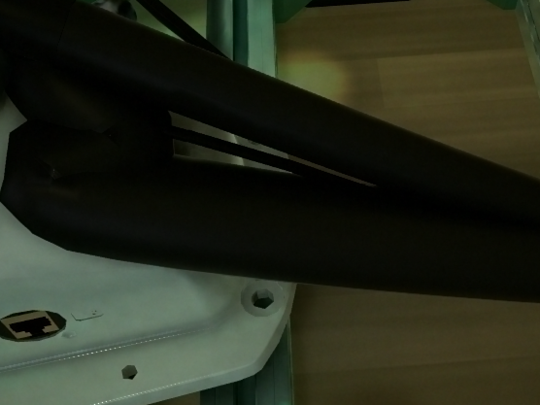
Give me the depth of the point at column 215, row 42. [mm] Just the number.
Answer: 410
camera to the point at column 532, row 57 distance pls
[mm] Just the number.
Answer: 427
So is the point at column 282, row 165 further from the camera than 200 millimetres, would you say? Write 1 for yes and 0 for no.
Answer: 1
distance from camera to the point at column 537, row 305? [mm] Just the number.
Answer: 352
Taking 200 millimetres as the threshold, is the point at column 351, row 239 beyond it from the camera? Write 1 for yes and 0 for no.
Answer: 1
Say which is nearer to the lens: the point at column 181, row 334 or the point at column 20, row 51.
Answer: point at column 20, row 51
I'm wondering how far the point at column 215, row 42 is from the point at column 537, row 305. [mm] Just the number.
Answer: 215
